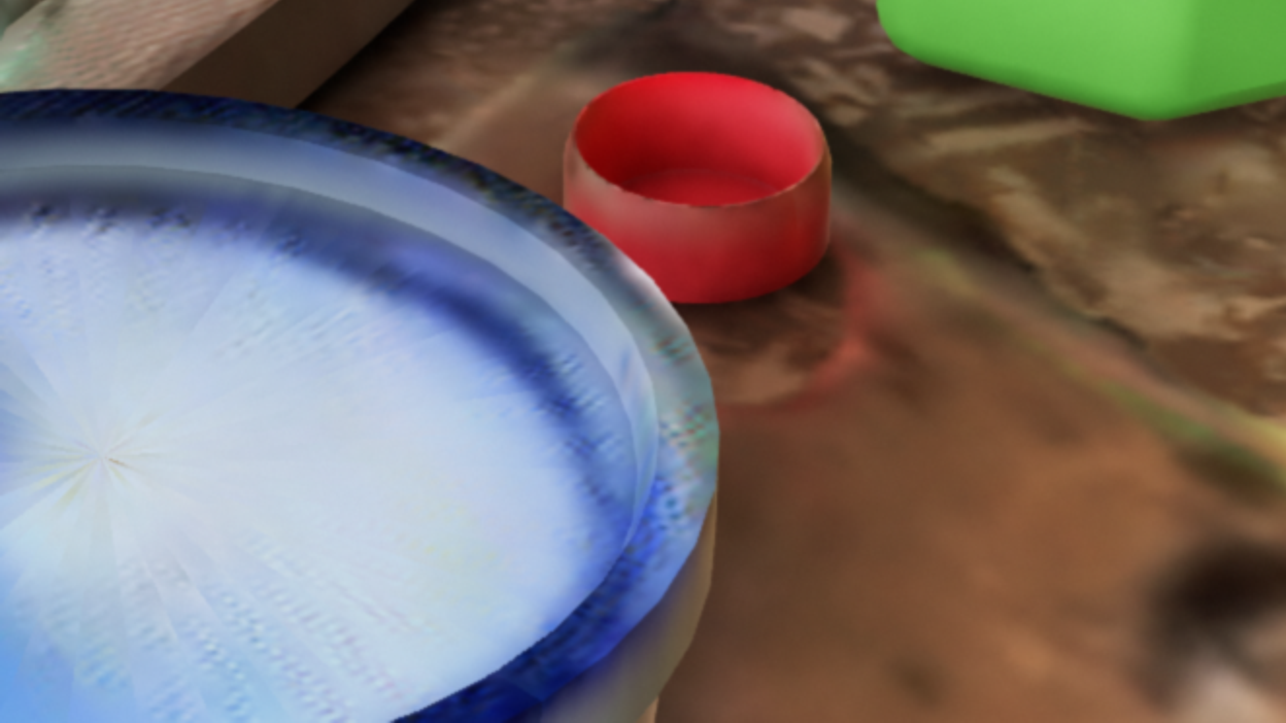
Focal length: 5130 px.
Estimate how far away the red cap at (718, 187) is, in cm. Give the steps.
True size ≈ 3.5 cm
Edges: (563, 187), (830, 187)
Size in pixels = 830 - 563 = 267 px
Distance from the camera = focal length · true size / size in pixels = 5130 · 3.5 / 267 = 67.2 cm
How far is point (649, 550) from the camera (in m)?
0.497
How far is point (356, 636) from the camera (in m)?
0.492
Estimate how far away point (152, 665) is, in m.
0.486
